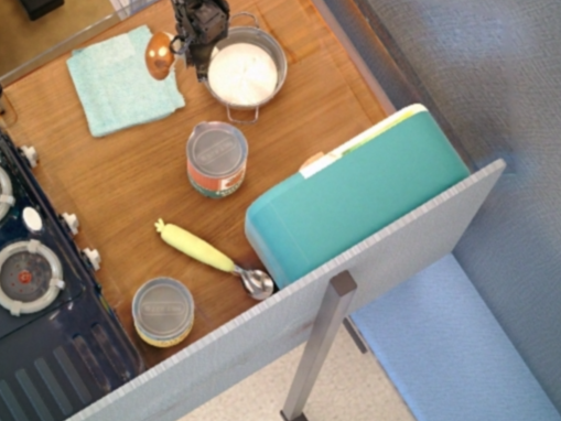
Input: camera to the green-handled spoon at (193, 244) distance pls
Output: 1.80 metres
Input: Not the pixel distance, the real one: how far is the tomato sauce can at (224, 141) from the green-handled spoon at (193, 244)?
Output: 0.12 metres
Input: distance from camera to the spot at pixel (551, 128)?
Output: 1.83 metres
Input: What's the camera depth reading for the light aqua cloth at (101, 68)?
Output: 1.86 metres
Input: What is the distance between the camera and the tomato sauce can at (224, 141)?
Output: 1.77 metres
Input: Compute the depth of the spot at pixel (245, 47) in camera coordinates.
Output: 1.88 metres
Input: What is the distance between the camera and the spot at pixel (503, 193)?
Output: 1.88 metres
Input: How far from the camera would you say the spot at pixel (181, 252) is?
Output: 1.82 metres
